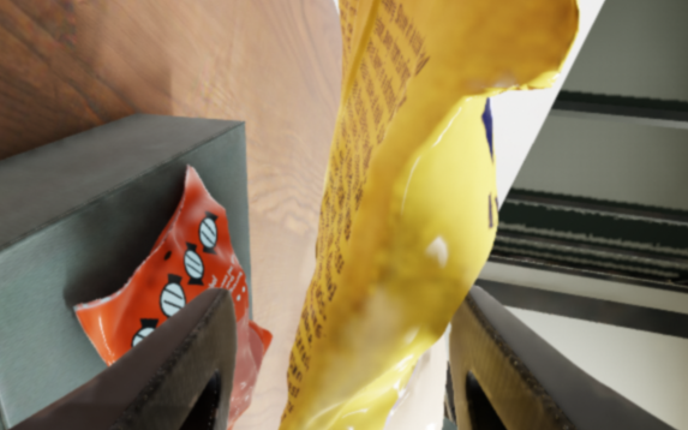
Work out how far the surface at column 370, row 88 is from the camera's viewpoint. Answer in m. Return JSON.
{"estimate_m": 0.07}
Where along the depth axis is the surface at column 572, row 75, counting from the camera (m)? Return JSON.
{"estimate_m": 1.08}
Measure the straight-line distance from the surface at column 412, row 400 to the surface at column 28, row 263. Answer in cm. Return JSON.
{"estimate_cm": 15}
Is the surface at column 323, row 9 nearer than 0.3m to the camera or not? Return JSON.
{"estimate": false}
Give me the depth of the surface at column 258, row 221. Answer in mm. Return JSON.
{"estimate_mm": 598}
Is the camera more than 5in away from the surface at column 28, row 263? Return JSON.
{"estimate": true}
